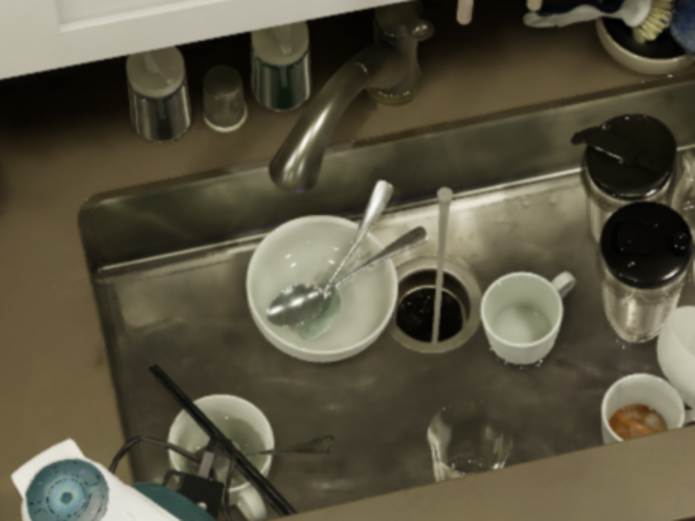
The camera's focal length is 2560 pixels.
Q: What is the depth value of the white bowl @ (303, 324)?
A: 9.1 ft
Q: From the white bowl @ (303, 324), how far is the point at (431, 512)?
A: 1.1 ft
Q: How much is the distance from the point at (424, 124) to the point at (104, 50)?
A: 2.3 ft
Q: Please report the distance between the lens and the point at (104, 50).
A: 6.9 ft
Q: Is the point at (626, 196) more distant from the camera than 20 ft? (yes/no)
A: no
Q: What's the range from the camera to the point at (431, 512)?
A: 8.3 ft
